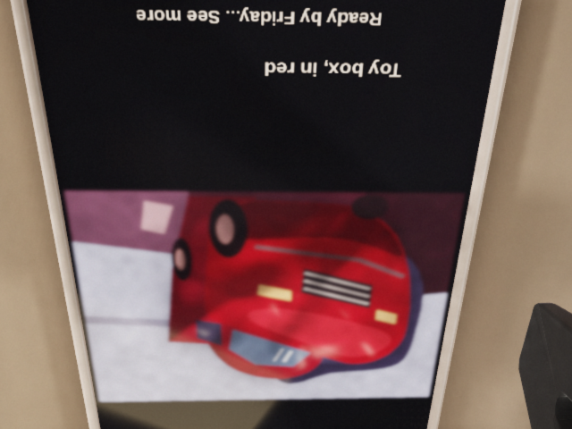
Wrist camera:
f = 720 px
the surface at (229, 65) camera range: 11.6 centimetres
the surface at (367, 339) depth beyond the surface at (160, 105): 2.9 centimetres
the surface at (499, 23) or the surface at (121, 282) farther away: the surface at (121, 282)
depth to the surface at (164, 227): 13.2 centimetres
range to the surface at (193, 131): 12.2 centimetres
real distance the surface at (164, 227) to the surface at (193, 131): 2.1 centimetres
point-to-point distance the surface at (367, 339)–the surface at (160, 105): 6.5 centimetres
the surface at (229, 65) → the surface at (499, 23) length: 4.3 centimetres
